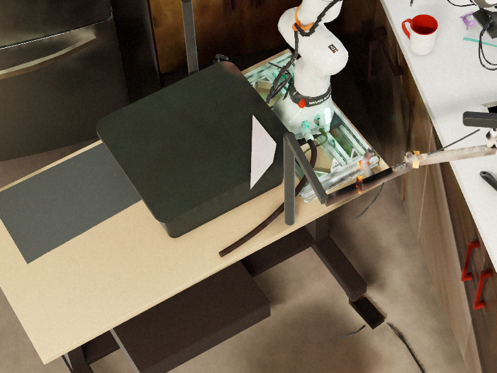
Along the camera's viewing axis, the thick brown cord near <232, 246> is 3.72 meters out.
The camera sees the dark rounded square slab near <187, 171> at a depth of 3.69 meters.
From the lens, the white red mug near <421, 31> is about 4.11 meters away.
The white red mug near <421, 31> is approximately 0.11 meters in width.
